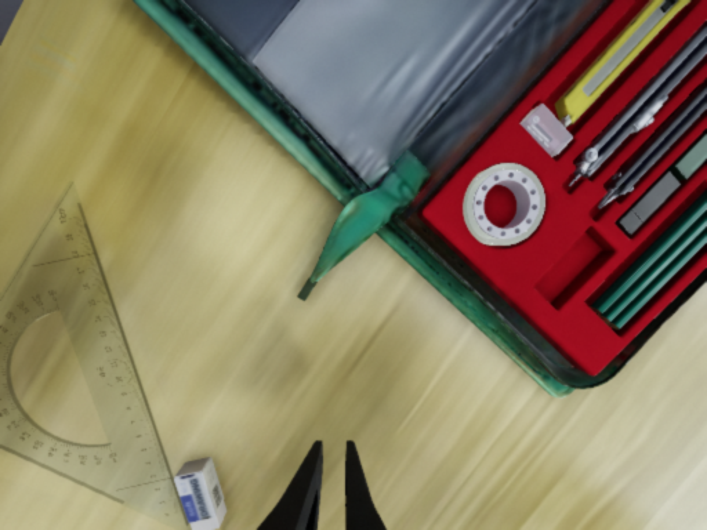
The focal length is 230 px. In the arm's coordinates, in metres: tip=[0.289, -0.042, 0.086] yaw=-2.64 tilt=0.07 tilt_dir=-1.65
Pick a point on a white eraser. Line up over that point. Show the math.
White eraser: at (199, 501)
Going straight down, the gripper lands at: (338, 380)
Offset right in the image: about -0.088 m
Offset up in the image: about -0.074 m
Image right, in the arm's axes = (cos(yaw), sin(yaw)) = (cos(-2.64), sin(-2.64)) = (-0.877, -0.481)
Image up, in the arm's axes = (-sin(yaw), cos(yaw)) = (0.481, -0.877)
Move = offset right * image right + offset up * image up = -0.088 * (-0.877, -0.481) + (-0.074) * (0.481, -0.877) = (0.042, 0.107) m
Target = tip + move = (0.289, -0.042) + (0.042, 0.107) = (0.331, 0.065) m
Length of the move = sqrt(0.042^2 + 0.107^2) = 0.115 m
Lined up before moving (within 0.02 m)? 0.115 >= 0.02, so no
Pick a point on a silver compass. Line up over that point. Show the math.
Silver compass: at (685, 61)
Going straight down, the gripper lands at: (338, 380)
Offset right in the image: about 0.187 m
Offset up in the image: about 0.188 m
Image right, in the arm's axes = (cos(yaw), sin(yaw)) = (cos(-2.64), sin(-2.64)) = (-0.877, -0.481)
Image up, in the arm's axes = (-sin(yaw), cos(yaw)) = (0.481, -0.877)
Move = offset right * image right + offset up * image up = 0.187 * (-0.877, -0.481) + 0.188 * (0.481, -0.877) = (-0.074, -0.255) m
Target = tip + move = (0.289, -0.042) + (-0.074, -0.255) = (0.215, -0.297) m
Length of the move = sqrt((-0.074)^2 + (-0.255)^2) = 0.266 m
Lined up before moving (within 0.02 m)? 0.266 >= 0.02, so no
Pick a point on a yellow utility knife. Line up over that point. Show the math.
Yellow utility knife: at (623, 42)
Going straight down, the gripper lands at: (338, 380)
Offset right in the image: about 0.152 m
Offset up in the image: about 0.197 m
Image right, in the arm's axes = (cos(yaw), sin(yaw)) = (cos(-2.64), sin(-2.64)) = (-0.877, -0.481)
Image up, in the arm's axes = (-sin(yaw), cos(yaw)) = (0.481, -0.877)
Move = offset right * image right + offset up * image up = 0.152 * (-0.877, -0.481) + 0.197 * (0.481, -0.877) = (-0.039, -0.246) m
Target = tip + move = (0.289, -0.042) + (-0.039, -0.246) = (0.250, -0.288) m
Length of the move = sqrt((-0.039)^2 + (-0.246)^2) = 0.249 m
Lined up before moving (within 0.02 m)? 0.249 >= 0.02, so no
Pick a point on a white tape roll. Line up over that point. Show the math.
White tape roll: at (497, 175)
Going straight down, the gripper lands at: (338, 380)
Offset right in the image: about 0.087 m
Offset up in the image: about 0.127 m
Image right, in the arm's axes = (cos(yaw), sin(yaw)) = (cos(-2.64), sin(-2.64)) = (-0.877, -0.481)
Image up, in the arm's axes = (-sin(yaw), cos(yaw)) = (0.481, -0.877)
Move = offset right * image right + offset up * image up = 0.087 * (-0.877, -0.481) + 0.127 * (0.481, -0.877) = (-0.015, -0.153) m
Target = tip + move = (0.289, -0.042) + (-0.015, -0.153) = (0.274, -0.195) m
Length of the move = sqrt((-0.015)^2 + (-0.153)^2) = 0.154 m
Lined up before moving (within 0.02 m)? 0.154 >= 0.02, so no
